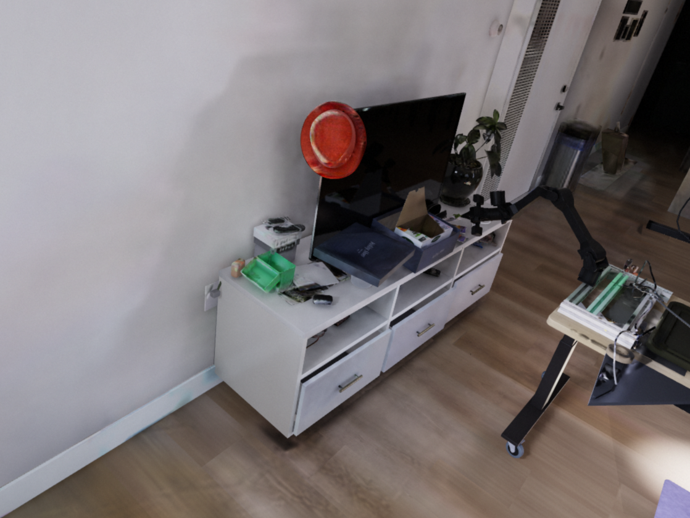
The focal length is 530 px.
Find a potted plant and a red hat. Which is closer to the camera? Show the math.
Potted plant: at (465, 168), depth ≈ 269.6 cm
Red hat: at (341, 131), depth ≈ 173.2 cm
Depths: 173.2 < 269.6
Closer to the camera: red hat
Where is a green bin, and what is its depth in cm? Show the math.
Pixel: (278, 269)
Endpoints: (253, 258), (290, 286)
Span in the image = √((290 − 253)² + (286 − 258)²) = 46 px
Actual span ≈ 16.8 cm
Depth = focal length × actual span ÷ span in the image = 530 × 16.8 ÷ 46 = 193.6 cm
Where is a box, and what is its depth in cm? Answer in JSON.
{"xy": [266, 231], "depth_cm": 196.8}
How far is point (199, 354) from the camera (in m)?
2.074
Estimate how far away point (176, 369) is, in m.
2.003
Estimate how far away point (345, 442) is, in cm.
209.8
